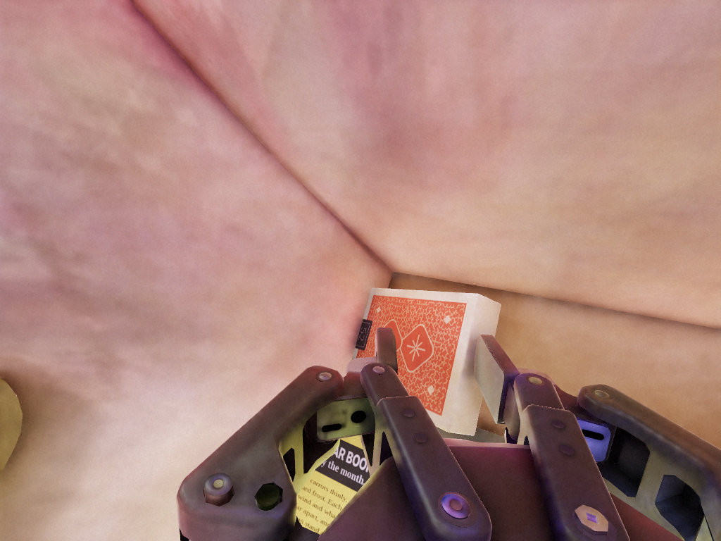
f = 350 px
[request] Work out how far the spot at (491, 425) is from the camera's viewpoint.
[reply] 0.203 m
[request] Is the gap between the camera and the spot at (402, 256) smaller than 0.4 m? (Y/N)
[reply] Y
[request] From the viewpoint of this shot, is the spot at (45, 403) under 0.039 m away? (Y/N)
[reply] N
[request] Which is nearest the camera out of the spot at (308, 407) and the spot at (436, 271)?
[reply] The spot at (308, 407)
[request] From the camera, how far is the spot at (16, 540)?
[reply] 0.095 m
